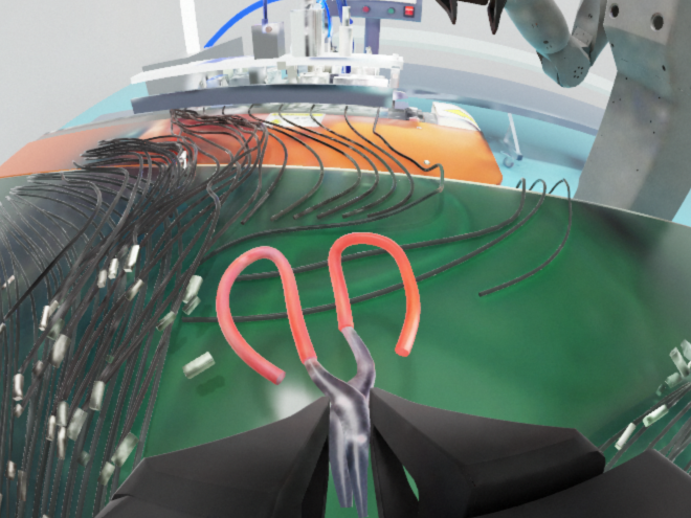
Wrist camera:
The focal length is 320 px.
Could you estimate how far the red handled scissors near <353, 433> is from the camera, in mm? Approx. 90 mm
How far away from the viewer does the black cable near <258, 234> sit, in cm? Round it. Approx. 24 cm
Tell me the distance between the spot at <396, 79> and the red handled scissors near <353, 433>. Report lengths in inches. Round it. Approx. 16 in
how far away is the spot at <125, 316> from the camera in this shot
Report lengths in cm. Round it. Approx. 17 cm
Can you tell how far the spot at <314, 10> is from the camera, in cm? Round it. Approx. 33 cm
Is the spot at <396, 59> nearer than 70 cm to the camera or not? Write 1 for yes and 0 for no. 1
